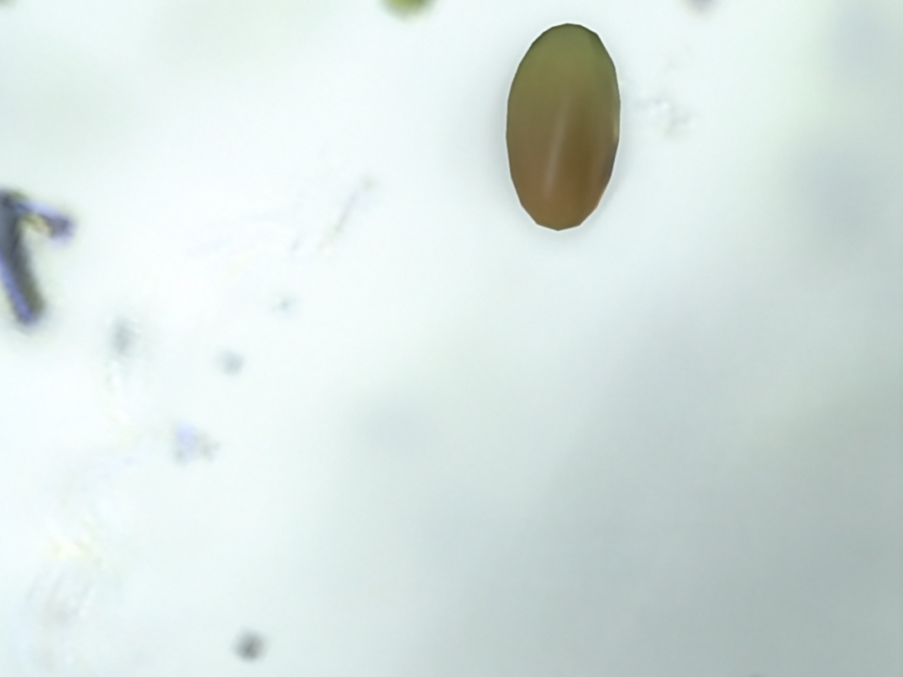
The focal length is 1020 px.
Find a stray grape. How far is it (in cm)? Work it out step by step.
Pixel: (580, 76)
Edge pixels: (559, 230), (566, 23)
Apparent size = √((566 − 559)² + (230 − 23)²) = 207 px
True size ≈ 2.7 cm
Depth = focal length × true size ÷ apparent size = 1020 × 2.7 ÷ 207 = 13.3 cm
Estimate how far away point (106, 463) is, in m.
0.154
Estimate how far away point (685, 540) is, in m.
0.152
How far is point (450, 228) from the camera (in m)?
0.141
